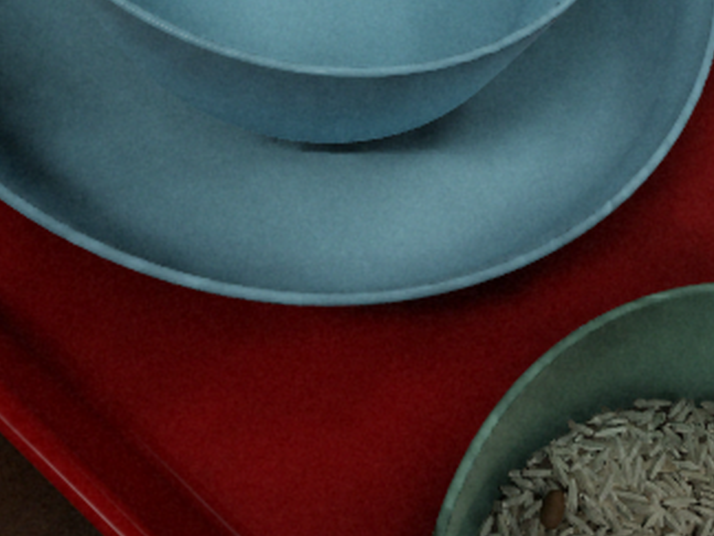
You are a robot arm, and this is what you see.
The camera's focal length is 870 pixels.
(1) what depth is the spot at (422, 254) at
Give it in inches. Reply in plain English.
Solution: Around 7.3 in.
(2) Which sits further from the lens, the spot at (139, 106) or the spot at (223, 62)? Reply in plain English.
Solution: The more distant is the spot at (139, 106).
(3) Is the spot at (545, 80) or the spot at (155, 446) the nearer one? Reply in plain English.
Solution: Pretty sure it's the spot at (155, 446).
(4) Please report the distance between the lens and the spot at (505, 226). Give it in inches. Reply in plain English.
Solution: Around 7.5 in.
